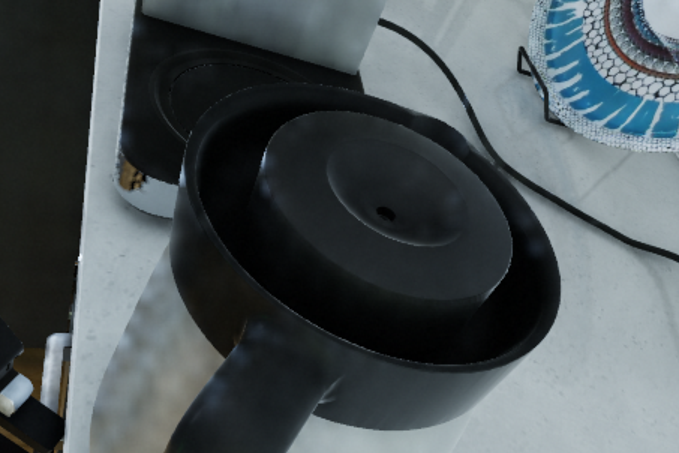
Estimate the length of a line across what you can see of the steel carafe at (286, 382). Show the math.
Real span ≈ 12.6 cm
Endpoints: (126, 325), (455, 443)
Apparent span = √((455 - 126)² + (443 - 325)²) = 350 px
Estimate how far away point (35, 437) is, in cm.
35.7
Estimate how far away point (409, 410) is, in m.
0.21
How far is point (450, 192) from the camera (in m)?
0.24
